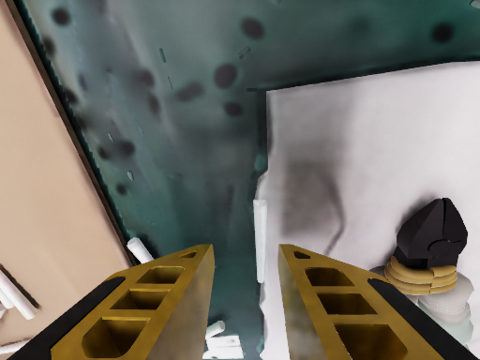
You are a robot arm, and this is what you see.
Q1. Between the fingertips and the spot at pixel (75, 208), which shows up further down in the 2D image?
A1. the fingertips

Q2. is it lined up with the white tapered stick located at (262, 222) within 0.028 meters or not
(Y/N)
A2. Y

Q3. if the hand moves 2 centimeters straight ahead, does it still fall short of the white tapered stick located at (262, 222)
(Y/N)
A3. N

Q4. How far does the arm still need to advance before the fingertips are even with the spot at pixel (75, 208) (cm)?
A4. 0.8 centimeters

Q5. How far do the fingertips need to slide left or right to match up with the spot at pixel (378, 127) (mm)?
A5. 45 millimeters right

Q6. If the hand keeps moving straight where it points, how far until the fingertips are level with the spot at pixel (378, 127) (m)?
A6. 0.008 meters

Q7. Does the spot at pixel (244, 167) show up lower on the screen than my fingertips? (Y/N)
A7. N

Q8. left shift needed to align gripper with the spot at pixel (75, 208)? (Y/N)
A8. Y

